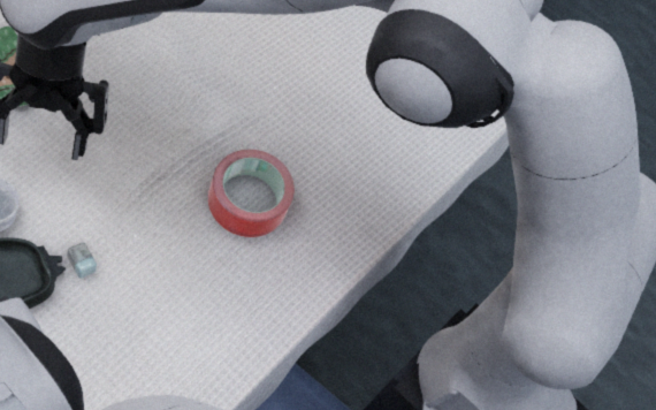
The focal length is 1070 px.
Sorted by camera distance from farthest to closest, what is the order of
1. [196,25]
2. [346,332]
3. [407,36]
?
[346,332], [196,25], [407,36]

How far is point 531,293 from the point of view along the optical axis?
0.994 m

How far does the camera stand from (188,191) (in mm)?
1387

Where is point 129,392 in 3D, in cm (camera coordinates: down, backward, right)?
(21.8, -124.6, -23.2)

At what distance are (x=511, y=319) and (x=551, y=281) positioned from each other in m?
0.061

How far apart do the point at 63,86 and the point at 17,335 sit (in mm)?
479

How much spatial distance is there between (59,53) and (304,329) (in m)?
0.451

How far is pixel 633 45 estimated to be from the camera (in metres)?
2.720

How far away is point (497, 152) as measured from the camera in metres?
1.640

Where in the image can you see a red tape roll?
(281, 189)

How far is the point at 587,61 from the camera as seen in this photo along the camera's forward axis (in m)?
0.844

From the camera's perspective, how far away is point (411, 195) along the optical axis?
4.819ft

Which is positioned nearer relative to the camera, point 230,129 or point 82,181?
point 82,181

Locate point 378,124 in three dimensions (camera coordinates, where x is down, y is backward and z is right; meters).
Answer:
(-0.113, -1.510, 0.071)

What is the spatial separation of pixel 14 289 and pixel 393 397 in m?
0.491

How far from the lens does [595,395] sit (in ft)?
7.310

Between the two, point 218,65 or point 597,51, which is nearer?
point 597,51

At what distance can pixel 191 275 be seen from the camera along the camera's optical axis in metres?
1.333
